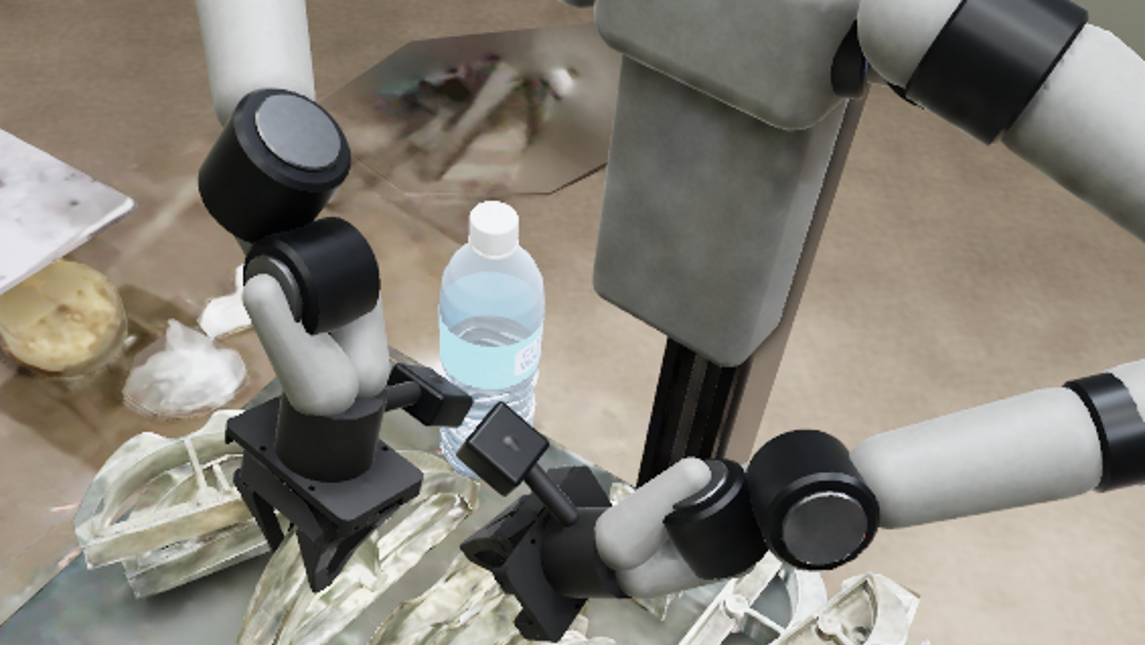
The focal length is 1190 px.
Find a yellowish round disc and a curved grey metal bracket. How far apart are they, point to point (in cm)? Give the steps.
Yellowish round disc: at (61, 297), depth ≈ 225.2 cm
Curved grey metal bracket: at (132, 536), depth ≈ 84.6 cm
Gap in the image plane ≈ 64.1 cm
Depth gap = 225.2 − 84.6 = 140.6 cm
Straight-line distance = √(gap in the image plane² + depth gap²) = √(64.1² + 140.6²) = 154.5 cm
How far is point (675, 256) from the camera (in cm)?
102.2
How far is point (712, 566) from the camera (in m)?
0.688
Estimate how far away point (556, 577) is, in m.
0.733
